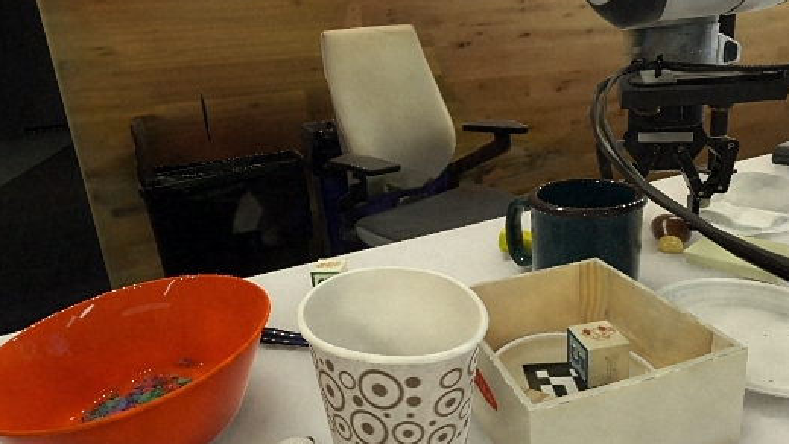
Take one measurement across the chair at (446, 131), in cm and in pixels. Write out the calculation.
Real size ≈ 57.3 cm
Opposite edges: (339, 139), (527, 126)
Apparent size = sqrt((527 - 339)^2 + (139 - 126)^2) = 188 px
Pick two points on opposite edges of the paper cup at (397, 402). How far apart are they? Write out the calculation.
Real size ≈ 7.2 cm
Opposite edges: (328, 423), (474, 381)
Apparent size = sqrt((474 - 328)^2 + (423 - 381)^2) = 152 px
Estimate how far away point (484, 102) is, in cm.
230.8
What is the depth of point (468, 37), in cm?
220.8
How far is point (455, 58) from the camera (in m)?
2.20
